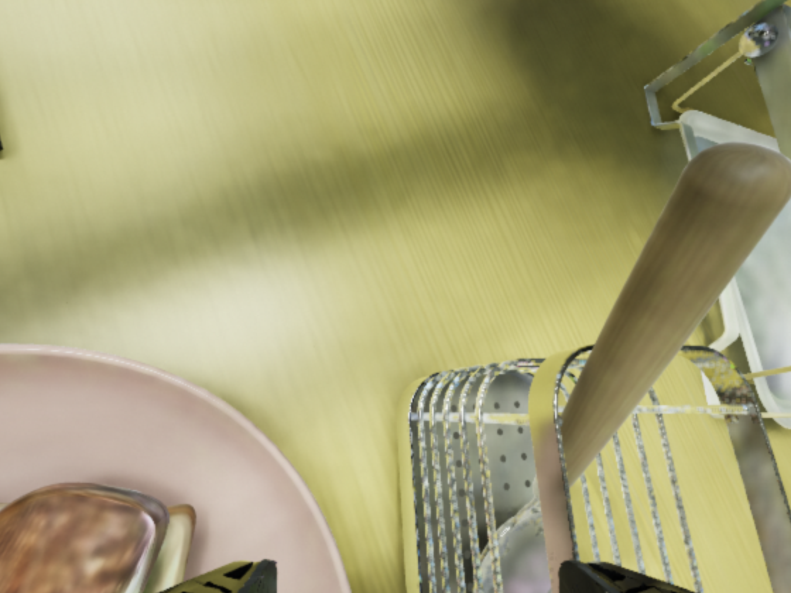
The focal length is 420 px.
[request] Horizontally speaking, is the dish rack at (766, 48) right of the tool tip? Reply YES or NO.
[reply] YES
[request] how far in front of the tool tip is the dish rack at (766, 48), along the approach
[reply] 187 mm
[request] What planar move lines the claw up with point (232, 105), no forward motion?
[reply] left: 78 mm, then up: 136 mm
